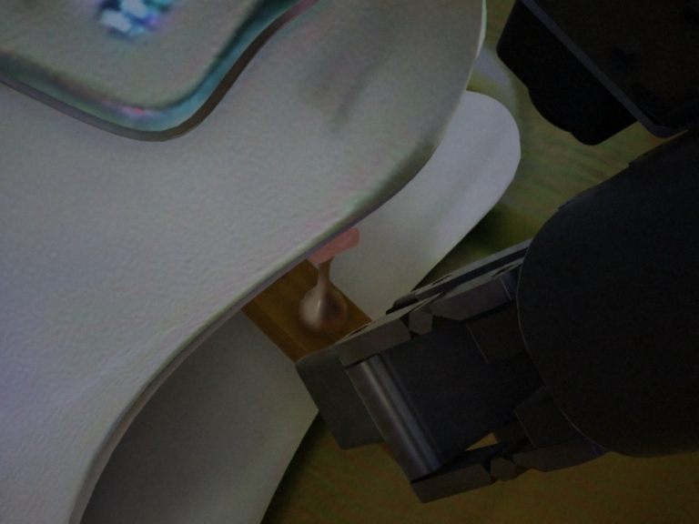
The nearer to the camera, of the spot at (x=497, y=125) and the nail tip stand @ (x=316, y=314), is the nail tip stand @ (x=316, y=314).
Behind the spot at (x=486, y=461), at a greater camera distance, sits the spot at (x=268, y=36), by 74 millimetres.
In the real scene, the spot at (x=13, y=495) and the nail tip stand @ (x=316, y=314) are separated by 85 millimetres, point to point.
